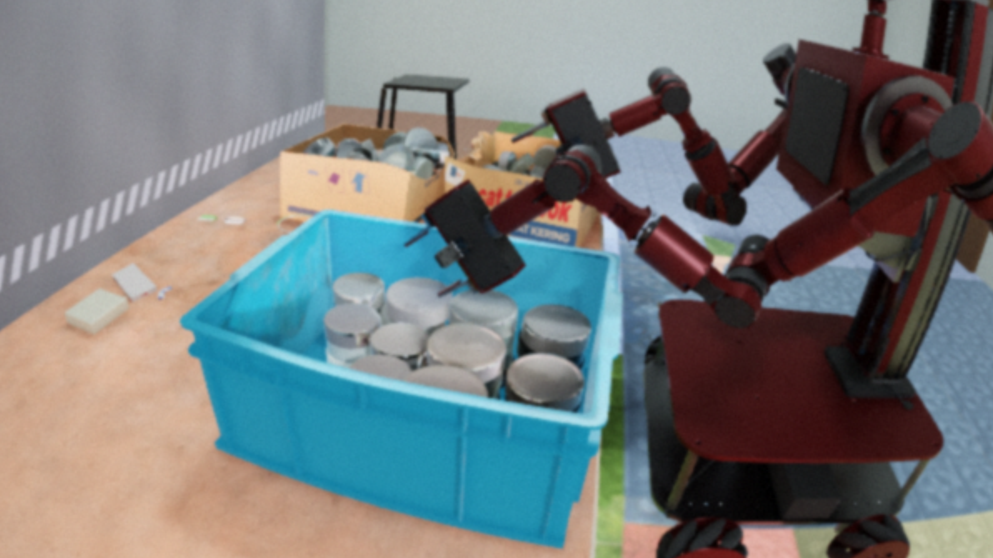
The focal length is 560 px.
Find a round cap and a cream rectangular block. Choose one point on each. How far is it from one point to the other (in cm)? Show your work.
Round cap: pixel (462, 348), depth ~ 78.1 cm
Cream rectangular block: pixel (105, 312), depth ~ 97.0 cm
Difference across the image ~ 76.4 cm
Depth difference = 97.0 - 78.1 = 18.9 cm
Straight-line distance = sqrt(difference across the image**2 + depth difference**2) = sqrt(76.4**2 + 18.9**2) = 78.7 cm
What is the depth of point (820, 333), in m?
1.148
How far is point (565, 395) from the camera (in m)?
0.740
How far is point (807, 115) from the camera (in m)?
0.879
